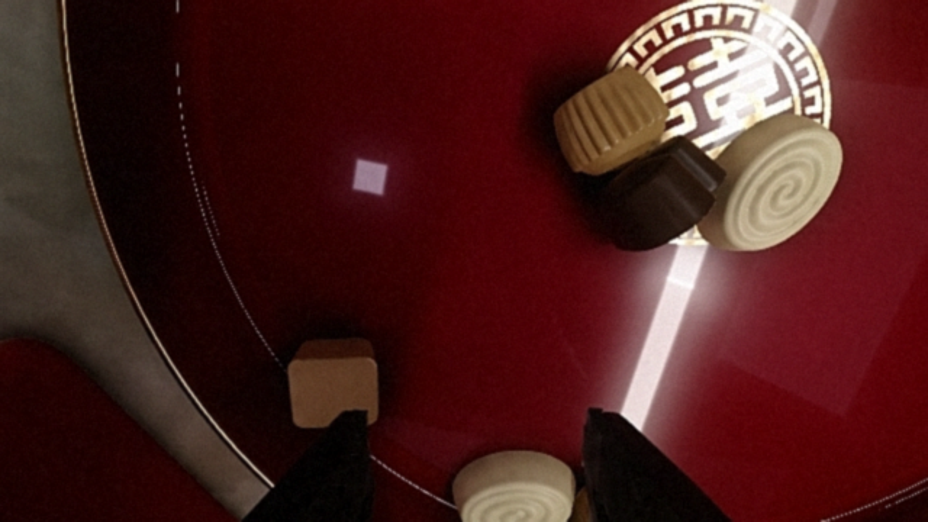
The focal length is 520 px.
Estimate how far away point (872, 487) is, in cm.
16.8
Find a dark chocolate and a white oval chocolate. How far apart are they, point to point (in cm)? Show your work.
Dark chocolate: pixel (628, 216), depth ≈ 12.0 cm
White oval chocolate: pixel (789, 181), depth ≈ 12.7 cm
Difference across the image ≈ 4.2 cm
Depth difference = 12.7 - 12.0 = 0.7 cm
Distance = √(difference across the image² + depth difference²) = √(4.2² + 0.7²) = 4.3 cm
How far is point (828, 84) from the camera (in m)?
0.133
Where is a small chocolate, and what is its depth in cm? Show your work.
Position in the image: (353, 382)
Edges: (288, 384), (376, 381)
Apparent span = √((376 - 288)² + (384 - 381)²) = 88 px
True span ≈ 2.3 cm
Depth = focal length · true span / apparent span = 520 · 2.3 / 88 = 13.6 cm
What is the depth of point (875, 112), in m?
0.134
